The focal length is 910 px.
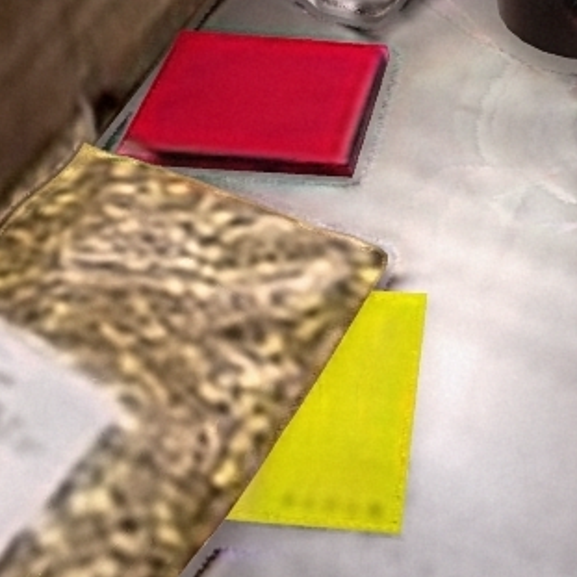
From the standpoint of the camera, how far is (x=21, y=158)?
1.284 feet

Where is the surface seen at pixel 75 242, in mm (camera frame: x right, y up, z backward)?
(-86, 19, -367)

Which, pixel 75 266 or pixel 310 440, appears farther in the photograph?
pixel 75 266

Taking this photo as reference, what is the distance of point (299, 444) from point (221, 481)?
0.030 meters

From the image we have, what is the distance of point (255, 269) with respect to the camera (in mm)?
349

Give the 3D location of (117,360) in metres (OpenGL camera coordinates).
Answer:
(-0.058, -0.024, -0.310)

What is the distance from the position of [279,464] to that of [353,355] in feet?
0.154

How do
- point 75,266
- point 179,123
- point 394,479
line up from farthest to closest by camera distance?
point 179,123 → point 75,266 → point 394,479

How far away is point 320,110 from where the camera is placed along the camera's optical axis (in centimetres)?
39.5

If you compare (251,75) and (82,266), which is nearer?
(82,266)

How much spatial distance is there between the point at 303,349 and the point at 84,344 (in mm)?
77

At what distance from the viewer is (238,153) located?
393 millimetres

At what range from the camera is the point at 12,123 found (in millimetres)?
381

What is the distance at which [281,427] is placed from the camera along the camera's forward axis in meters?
0.317

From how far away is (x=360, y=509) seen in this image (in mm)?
295

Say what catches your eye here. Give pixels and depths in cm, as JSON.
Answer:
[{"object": "yellow sheet", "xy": [351, 433], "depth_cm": 31.1}, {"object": "red flat block", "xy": [256, 110], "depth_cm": 40.6}]

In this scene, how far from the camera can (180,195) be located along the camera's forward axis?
38.4 centimetres

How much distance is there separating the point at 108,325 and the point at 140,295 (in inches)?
0.75
